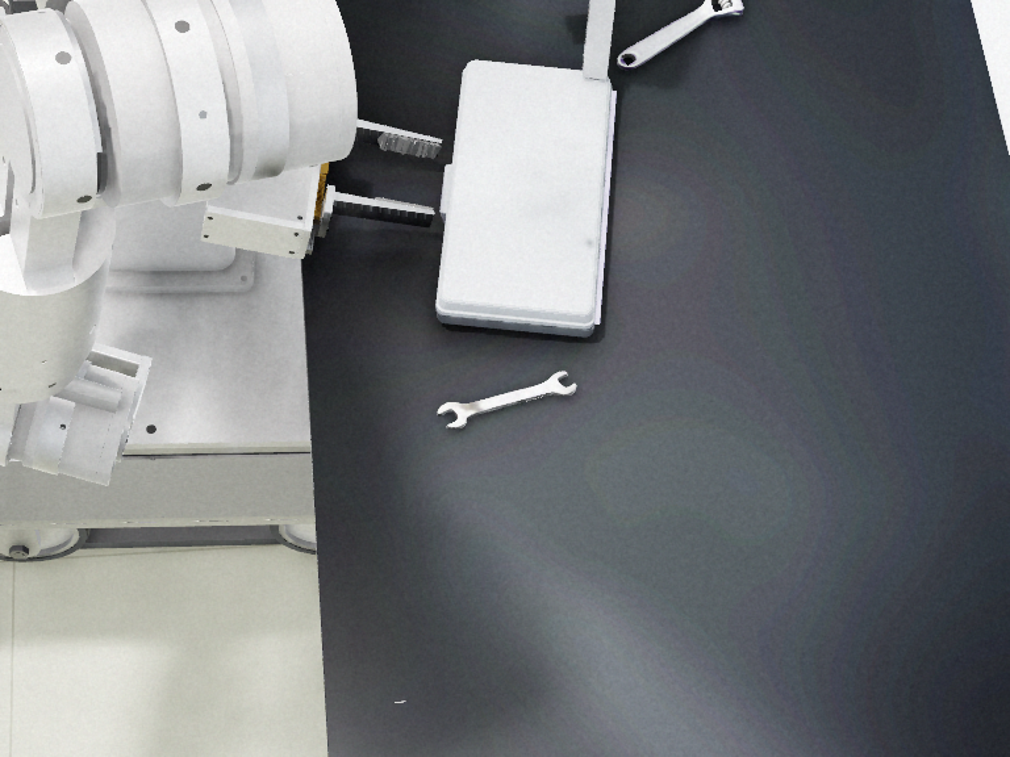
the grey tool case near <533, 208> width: 0.4 feet
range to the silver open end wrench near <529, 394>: 5.7 feet
